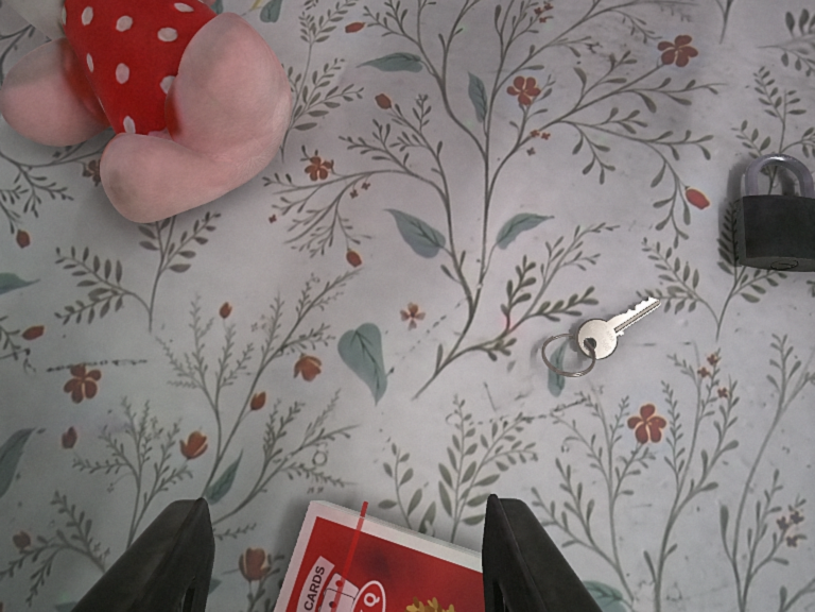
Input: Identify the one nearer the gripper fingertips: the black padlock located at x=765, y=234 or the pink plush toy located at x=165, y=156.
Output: the pink plush toy
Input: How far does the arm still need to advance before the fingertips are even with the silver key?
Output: ~119 mm
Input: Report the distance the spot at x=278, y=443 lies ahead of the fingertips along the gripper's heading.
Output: ~103 mm
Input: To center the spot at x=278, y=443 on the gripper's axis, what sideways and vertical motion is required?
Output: 39 mm left, 79 mm down
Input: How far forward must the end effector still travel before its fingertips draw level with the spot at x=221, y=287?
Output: ~158 mm
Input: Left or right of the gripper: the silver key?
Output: right
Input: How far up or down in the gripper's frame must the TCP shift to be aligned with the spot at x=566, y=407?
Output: 62 mm down
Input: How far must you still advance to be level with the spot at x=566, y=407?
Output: ~102 mm
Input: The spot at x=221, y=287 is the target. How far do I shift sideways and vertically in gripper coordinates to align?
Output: 69 mm left, 37 mm down
